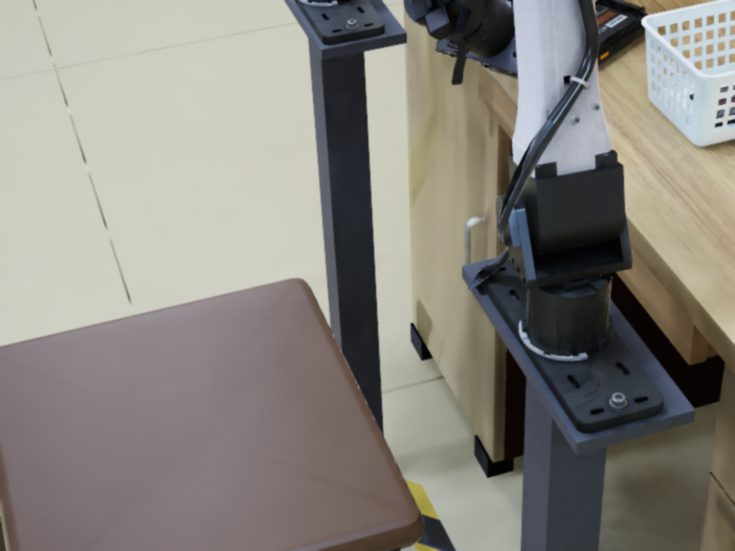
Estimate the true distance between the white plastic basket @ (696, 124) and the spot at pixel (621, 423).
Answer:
0.38 m
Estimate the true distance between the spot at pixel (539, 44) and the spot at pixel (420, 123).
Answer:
0.99 m
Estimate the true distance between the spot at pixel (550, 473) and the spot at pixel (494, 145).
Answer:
0.62 m
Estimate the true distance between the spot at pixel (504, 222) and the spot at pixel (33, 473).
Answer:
0.65 m
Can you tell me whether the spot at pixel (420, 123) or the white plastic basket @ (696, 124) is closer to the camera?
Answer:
The white plastic basket @ (696, 124)
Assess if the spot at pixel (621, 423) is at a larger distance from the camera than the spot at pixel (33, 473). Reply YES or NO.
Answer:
NO
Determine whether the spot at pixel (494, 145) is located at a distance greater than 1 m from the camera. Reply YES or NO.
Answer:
YES
